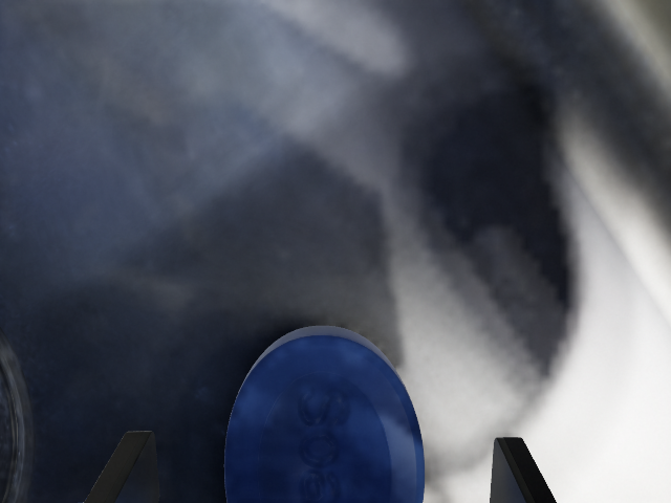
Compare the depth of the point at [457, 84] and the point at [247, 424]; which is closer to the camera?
point at [247, 424]
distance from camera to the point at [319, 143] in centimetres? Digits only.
21.7
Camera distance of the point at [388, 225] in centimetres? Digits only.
21.7
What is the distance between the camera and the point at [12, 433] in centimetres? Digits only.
22.1
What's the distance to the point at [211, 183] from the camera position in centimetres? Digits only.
21.7
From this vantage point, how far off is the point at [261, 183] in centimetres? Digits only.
21.7
